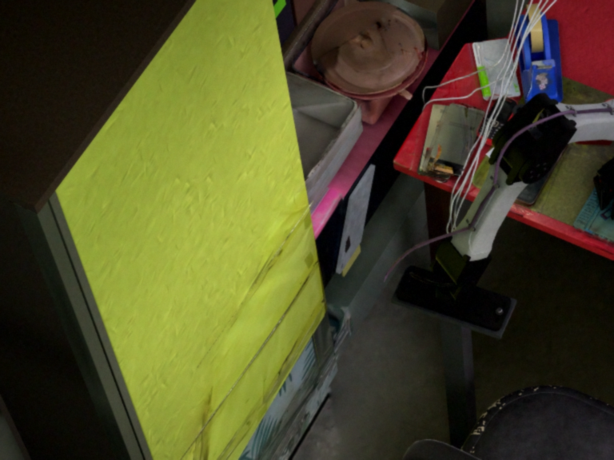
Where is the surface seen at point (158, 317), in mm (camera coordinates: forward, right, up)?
(3434, -240, -142)

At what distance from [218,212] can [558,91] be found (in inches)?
32.96

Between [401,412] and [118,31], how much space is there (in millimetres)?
1560

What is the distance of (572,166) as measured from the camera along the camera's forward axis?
12.921 feet

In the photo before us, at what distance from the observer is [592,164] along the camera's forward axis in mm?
3937

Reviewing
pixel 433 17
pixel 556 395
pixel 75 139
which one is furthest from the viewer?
pixel 433 17

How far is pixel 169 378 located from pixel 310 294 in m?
0.58

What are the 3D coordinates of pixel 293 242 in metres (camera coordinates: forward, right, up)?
(3.890, -0.024, -0.023)

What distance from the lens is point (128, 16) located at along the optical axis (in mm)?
3051

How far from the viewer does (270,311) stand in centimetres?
391.3

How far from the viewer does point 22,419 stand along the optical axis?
3709mm

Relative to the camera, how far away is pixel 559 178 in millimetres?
3927

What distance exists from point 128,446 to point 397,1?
1178 millimetres

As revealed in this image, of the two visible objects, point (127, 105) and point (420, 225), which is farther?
point (420, 225)

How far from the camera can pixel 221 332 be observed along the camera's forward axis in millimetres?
3720

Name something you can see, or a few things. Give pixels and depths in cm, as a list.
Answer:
- round lid (391,46): 417.1 cm

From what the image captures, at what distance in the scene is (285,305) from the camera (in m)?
3.98

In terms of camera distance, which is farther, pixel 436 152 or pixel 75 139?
pixel 436 152
